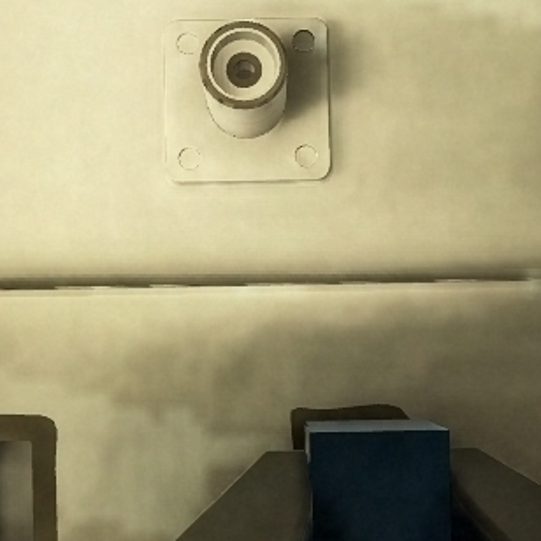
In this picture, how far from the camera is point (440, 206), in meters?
About 0.126 m from the camera.
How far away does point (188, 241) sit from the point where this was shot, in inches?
About 4.9 in.
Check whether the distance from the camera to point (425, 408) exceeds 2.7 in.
yes
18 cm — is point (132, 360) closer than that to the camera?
yes
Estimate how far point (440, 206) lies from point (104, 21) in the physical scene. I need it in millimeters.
That's roughly 42 mm.
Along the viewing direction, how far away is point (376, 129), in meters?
It's 0.126 m away.
